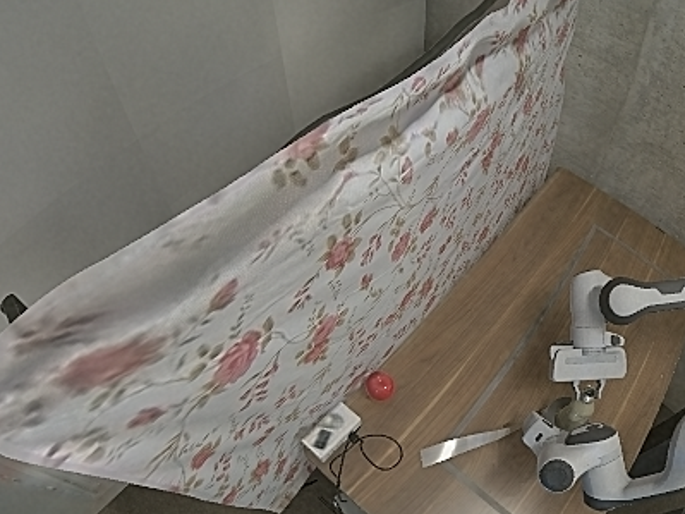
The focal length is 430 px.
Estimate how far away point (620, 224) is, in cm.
133.6
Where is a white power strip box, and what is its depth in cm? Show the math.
Location: (321, 446)
Edges: (311, 451), (352, 410)
Apparent size = sqrt((352 - 311)^2 + (451 - 410)^2) = 58 px
Real size: about 14.2 cm
Depth = focal length * real size / apparent size = 430 * 14.2 / 58 = 105.3 cm
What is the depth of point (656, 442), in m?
1.28
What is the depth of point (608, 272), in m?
1.23
